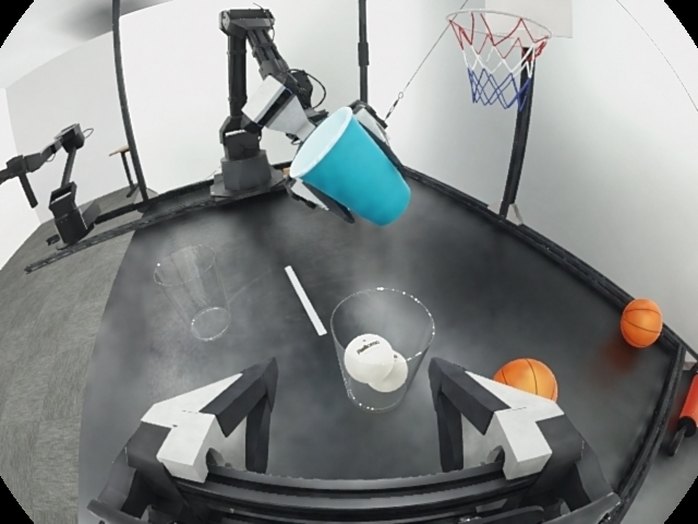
| Vertical TCP aim correction toward the blue cup at (362, 169) (wrist cam) | up |
| the clear glass at (195, 292) sideways distance from gripper (millimeters) | 156 to the left |
| end effector to the blue cup at (362, 169) axial (millimeters) | 142 |
| gripper approach offset of the basketball at (647, 322) (millimeters) | 50 |
| finger-to-surface at (325, 271) gap (millimeters) | 266 |
| L/R of the blue cup at (362, 169) w.r.t. gripper | right |
| TCP correction for the surface at (327, 224) (millimeters) | 42 to the left, then 21 up |
| Up/down (gripper camera) from the gripper axis to the surface at (292, 120) | up |
